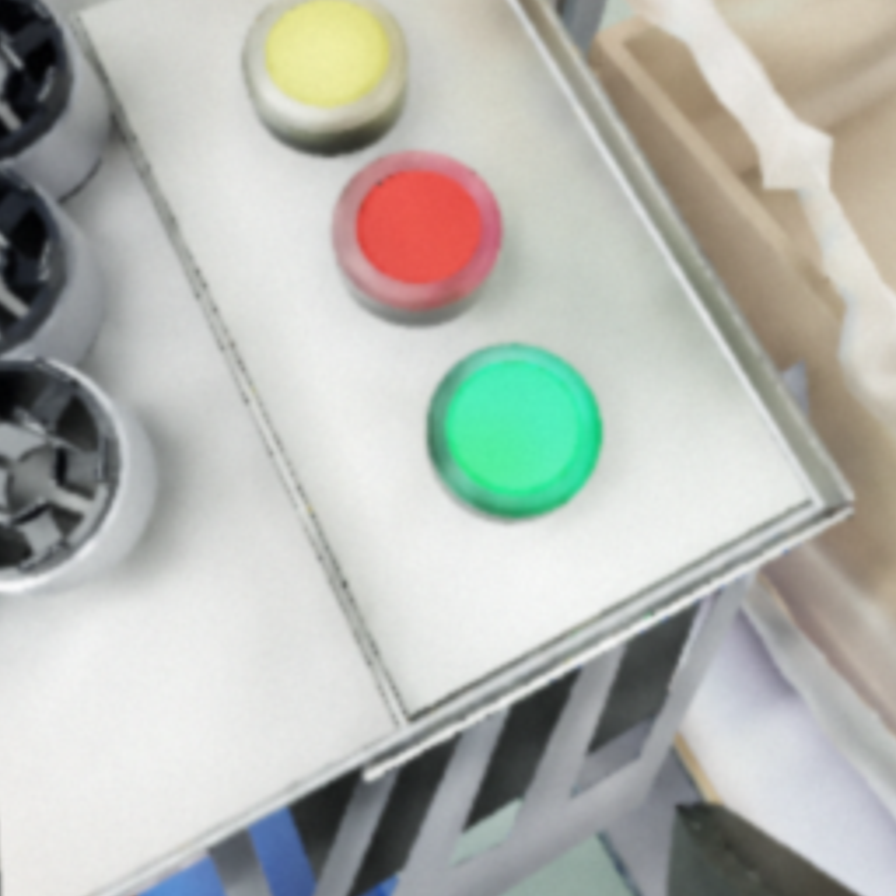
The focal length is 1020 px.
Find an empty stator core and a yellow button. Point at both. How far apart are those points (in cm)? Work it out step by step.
Empty stator core: at (57, 103), depth: about 17.0 cm
Yellow button: at (330, 71), depth: about 18.3 cm
Gap in the image plane: about 4.5 cm
Depth gap = 18.3 - 17.0 = 1.3 cm
Distance = sqrt(gap in the image plane^2 + depth gap^2) = sqrt(4.5^2 + 1.3^2) = 4.7 cm
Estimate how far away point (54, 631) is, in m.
0.168
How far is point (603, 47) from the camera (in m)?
0.199
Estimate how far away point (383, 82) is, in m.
0.184
